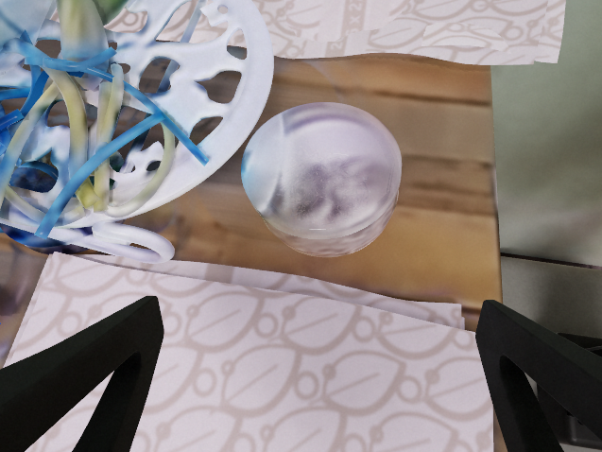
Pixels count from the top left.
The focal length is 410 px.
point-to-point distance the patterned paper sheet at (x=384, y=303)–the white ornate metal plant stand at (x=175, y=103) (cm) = 17.8
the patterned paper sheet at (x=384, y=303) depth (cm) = 25.8
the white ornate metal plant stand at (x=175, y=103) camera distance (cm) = 24.7
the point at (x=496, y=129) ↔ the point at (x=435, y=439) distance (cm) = 43.8
